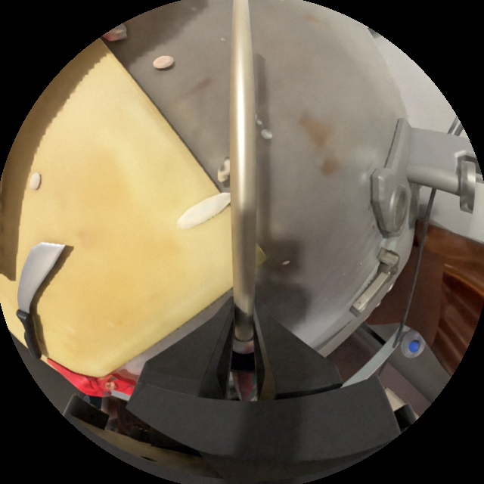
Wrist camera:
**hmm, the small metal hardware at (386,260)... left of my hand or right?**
Right.

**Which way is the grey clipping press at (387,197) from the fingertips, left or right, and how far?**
Right by 242 millimetres.

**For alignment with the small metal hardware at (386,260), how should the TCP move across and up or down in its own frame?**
Right by 324 millimetres, down by 70 millimetres.

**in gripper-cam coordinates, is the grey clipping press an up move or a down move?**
Up.

